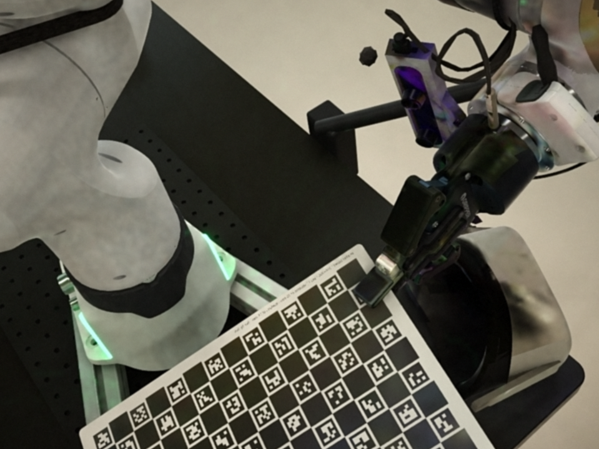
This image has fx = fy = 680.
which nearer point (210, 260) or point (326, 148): point (210, 260)
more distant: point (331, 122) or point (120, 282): point (331, 122)
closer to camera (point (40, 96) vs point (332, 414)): point (40, 96)
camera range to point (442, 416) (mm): 497
